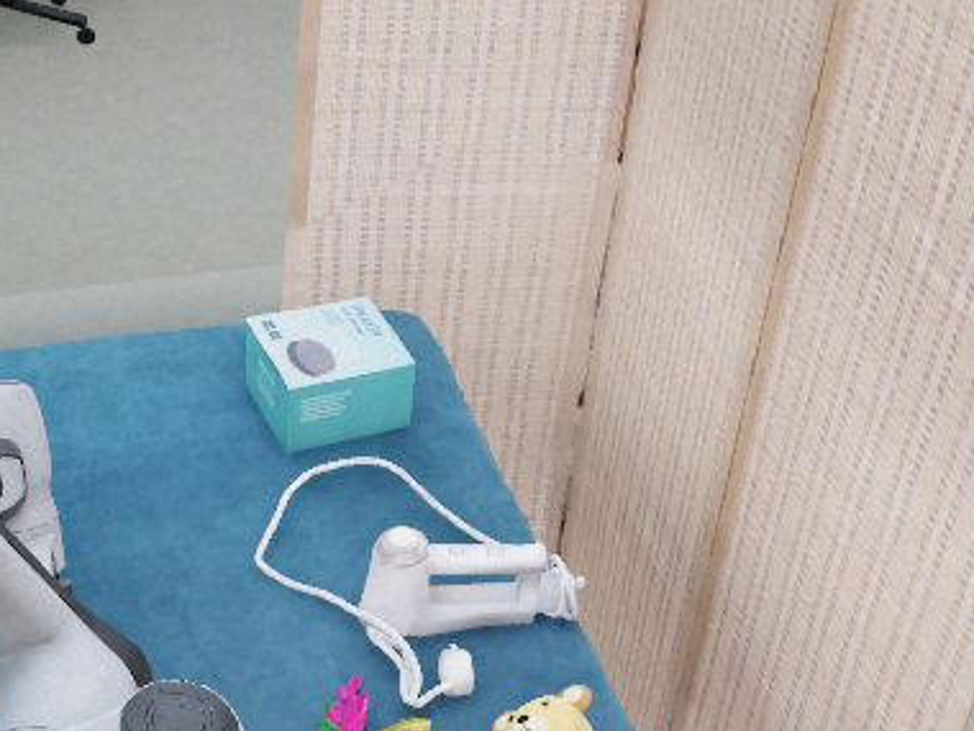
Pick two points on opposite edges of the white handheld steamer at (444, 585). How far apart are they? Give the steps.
Real size ≈ 21.7 cm
Endpoints: (369, 576), (576, 603)
Apparent size = √((576 - 369)² + (603 - 576)²) = 209 px
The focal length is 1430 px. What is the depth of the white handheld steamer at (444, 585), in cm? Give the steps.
Distance from the camera = focal length · real size / apparent size = 1430 · 21.7 / 209 = 148.5 cm
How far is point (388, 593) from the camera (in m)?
1.453
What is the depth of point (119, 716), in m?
0.853
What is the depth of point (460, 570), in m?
1.463
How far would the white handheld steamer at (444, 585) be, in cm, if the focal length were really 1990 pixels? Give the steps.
Distance from the camera = focal length · real size / apparent size = 1990 · 21.7 / 209 = 206.6 cm
